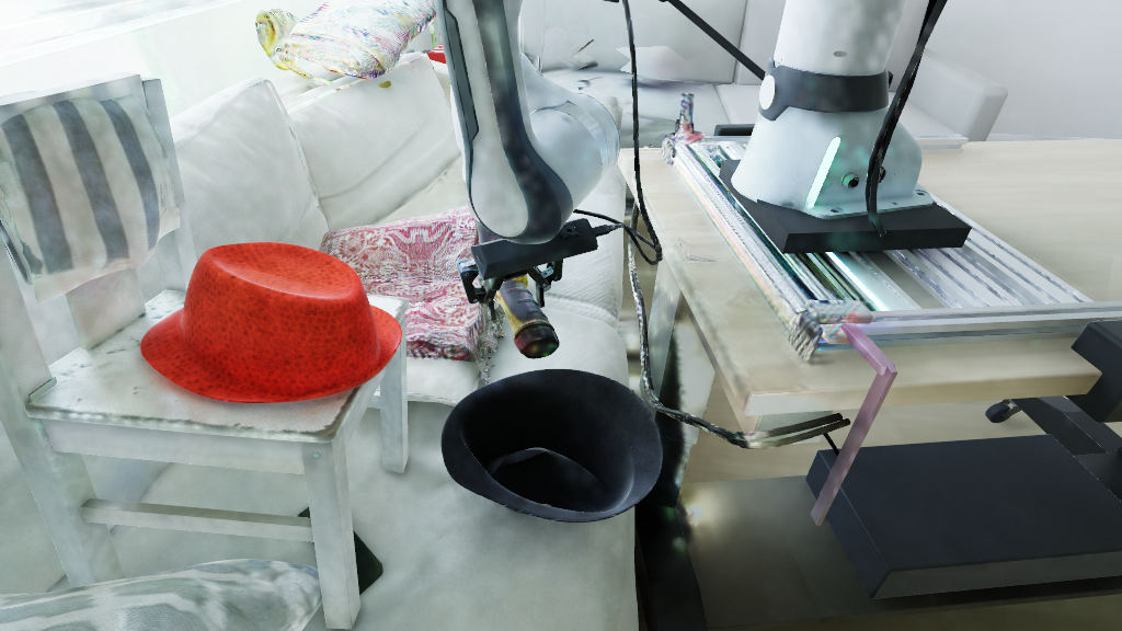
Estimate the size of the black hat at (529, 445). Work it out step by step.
True size ≈ 26.7 cm
Edge pixels: (440, 445), (661, 445)
Apparent size = 661 - 440 = 221 px
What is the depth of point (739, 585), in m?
0.929
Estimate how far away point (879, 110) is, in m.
0.577
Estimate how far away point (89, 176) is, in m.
0.503
